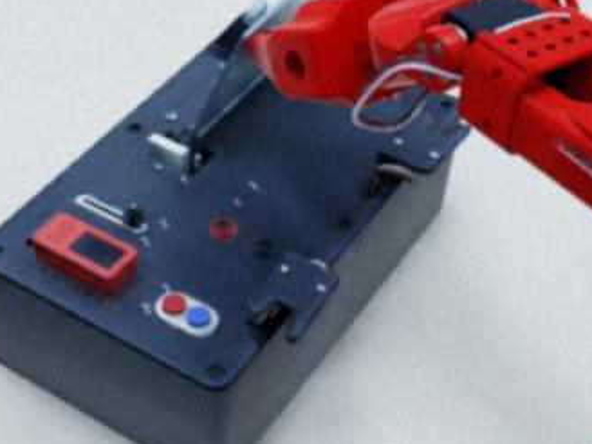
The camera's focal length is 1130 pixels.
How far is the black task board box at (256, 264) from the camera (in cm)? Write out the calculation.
Actual size ≈ 17.3 cm
Edges: (124, 118), (333, 348)
Size in pixels = √((333 - 124)² + (348 - 118)²) = 311 px
Depth = focal length × actual size / size in pixels = 1130 × 17.3 / 311 = 62.9 cm
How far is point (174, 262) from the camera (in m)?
0.560
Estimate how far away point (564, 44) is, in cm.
39.6
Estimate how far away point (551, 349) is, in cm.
62.6
